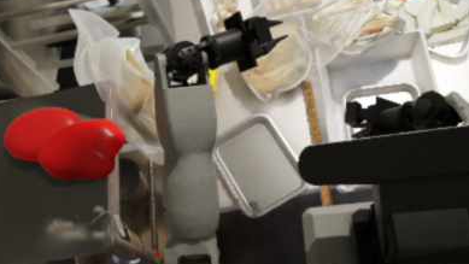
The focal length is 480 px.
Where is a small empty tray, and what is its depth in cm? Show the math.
Position in the image: (261, 183)
Endpoints: (226, 183), (290, 146)
Apparent size = √((290 - 226)² + (183 - 146)²) = 74 px
True size ≈ 18.4 cm
Depth = focal length × true size / apparent size = 480 × 18.4 / 74 = 119.4 cm
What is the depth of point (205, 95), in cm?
83.6
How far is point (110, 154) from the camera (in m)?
0.96
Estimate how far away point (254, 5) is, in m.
1.40
